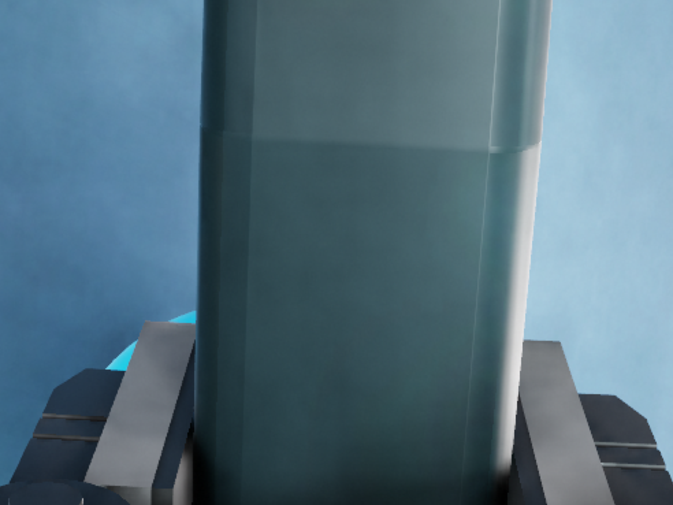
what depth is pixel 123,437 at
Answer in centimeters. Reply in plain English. The z-distance from the camera to pixel 123,437 is 12.9 cm.
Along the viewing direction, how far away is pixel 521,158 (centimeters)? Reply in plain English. The z-distance from the camera to pixel 521,158 is 12.0 cm.
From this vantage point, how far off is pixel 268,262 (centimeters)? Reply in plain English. In camera coordinates, pixel 268,262 has a depth of 12.2 cm.
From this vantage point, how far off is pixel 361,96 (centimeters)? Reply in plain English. Pixel 361,96 has a depth from the camera of 11.9 cm.
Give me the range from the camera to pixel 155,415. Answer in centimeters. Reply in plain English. The scene depth at pixel 155,415 is 13.4 cm.
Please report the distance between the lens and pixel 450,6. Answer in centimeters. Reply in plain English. In camera coordinates, pixel 450,6 has a depth of 11.7 cm.
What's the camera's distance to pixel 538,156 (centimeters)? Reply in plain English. Relative to the camera, pixel 538,156 sits at a depth of 12.2 cm.
